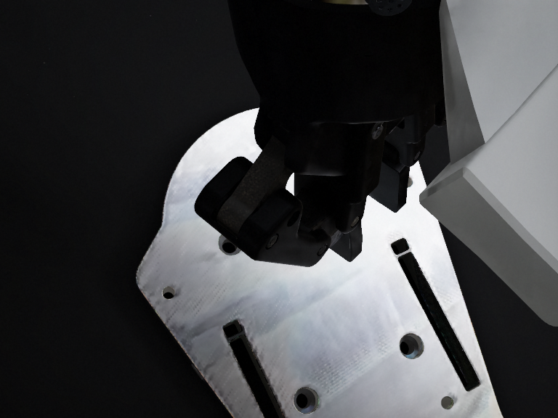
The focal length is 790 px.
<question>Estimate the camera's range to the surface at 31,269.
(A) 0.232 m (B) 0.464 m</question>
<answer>B</answer>
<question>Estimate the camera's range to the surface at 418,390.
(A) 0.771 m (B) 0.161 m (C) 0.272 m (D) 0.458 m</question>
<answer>D</answer>
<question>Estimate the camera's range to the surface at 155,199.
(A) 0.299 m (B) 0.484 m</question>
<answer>B</answer>
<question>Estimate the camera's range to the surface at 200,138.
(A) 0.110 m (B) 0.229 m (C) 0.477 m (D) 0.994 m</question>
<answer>C</answer>
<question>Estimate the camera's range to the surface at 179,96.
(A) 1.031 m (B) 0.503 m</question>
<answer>B</answer>
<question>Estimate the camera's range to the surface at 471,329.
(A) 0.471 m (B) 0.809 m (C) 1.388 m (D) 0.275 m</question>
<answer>A</answer>
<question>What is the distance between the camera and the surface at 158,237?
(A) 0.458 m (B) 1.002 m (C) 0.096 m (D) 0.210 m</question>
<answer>A</answer>
